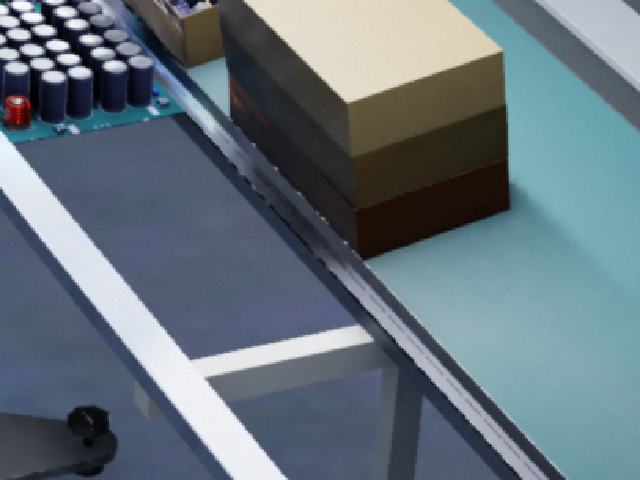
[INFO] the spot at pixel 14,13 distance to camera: 4.57 meters
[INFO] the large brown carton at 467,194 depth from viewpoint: 4.18 meters
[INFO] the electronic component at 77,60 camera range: 4.45 meters
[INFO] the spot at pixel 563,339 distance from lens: 3.99 meters
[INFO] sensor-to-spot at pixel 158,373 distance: 3.92 meters
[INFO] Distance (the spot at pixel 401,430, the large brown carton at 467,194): 0.31 meters
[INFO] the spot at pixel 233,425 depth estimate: 3.84 meters
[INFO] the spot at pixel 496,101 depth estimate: 4.12 meters
